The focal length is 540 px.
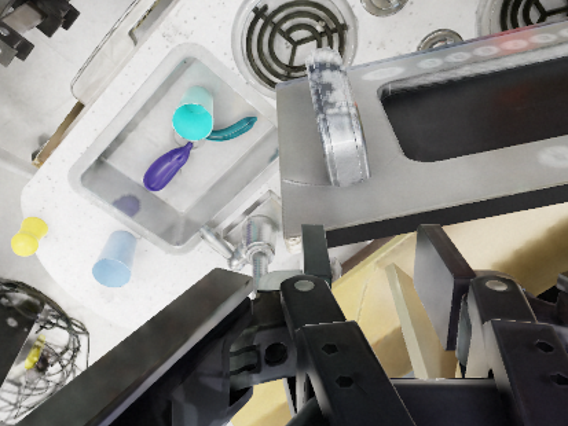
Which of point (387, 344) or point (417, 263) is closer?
point (417, 263)

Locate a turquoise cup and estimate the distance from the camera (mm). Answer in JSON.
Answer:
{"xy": [189, 111], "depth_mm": 685}

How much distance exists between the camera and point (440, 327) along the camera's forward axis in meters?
0.143

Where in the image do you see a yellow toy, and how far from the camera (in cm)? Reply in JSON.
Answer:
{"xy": [33, 230], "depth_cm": 67.9}

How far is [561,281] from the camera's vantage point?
4.68 inches

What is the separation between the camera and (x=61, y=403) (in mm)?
81

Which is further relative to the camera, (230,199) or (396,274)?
(230,199)

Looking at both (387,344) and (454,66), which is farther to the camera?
(387,344)

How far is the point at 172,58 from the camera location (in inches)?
22.98

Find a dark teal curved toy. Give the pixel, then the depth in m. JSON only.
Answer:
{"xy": [220, 136], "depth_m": 0.695}

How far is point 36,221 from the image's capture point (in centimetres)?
68.9

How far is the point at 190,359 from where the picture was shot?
0.100 meters

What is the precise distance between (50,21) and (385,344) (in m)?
0.412

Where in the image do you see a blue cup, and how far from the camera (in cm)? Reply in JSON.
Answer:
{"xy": [123, 256], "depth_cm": 66.8}

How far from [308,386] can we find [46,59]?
1.214m

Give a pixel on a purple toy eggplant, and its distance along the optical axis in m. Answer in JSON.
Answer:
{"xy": [156, 177], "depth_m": 0.711}

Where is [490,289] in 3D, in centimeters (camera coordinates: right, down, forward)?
(4.7, 1.7, 12.1)

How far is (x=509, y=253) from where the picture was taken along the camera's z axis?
0.437 m

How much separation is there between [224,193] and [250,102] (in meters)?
0.147

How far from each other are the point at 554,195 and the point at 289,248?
0.106 metres

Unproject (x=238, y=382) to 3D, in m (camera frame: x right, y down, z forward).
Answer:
(-0.010, 0.038, 0.121)

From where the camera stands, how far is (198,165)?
737 mm
